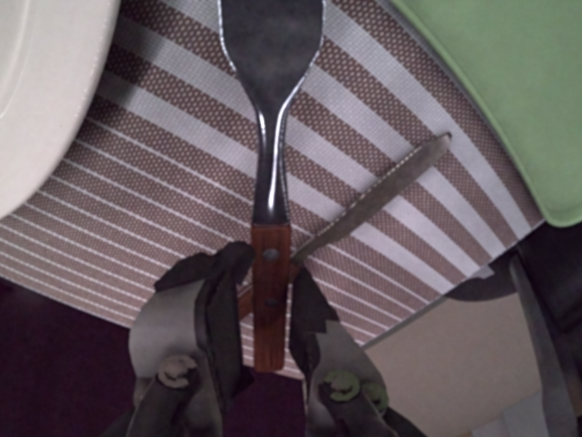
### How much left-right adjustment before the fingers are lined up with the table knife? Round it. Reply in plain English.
In the left-right direction, the table knife is displaced from the claw by 6 cm to the right.

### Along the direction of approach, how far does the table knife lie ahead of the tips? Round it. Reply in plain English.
The approach depth from the fingertips to the table knife is about 5 cm.

